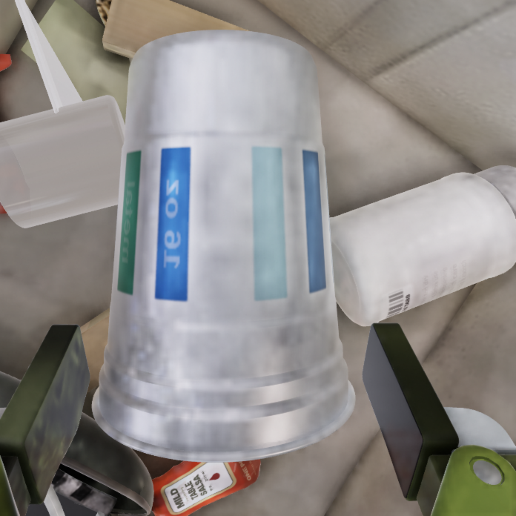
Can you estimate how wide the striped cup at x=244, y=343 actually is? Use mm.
Around 72 millimeters across.
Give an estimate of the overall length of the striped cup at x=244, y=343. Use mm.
My estimate is 126 millimeters.
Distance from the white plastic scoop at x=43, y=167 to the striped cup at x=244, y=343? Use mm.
They're about 99 millimeters apart.
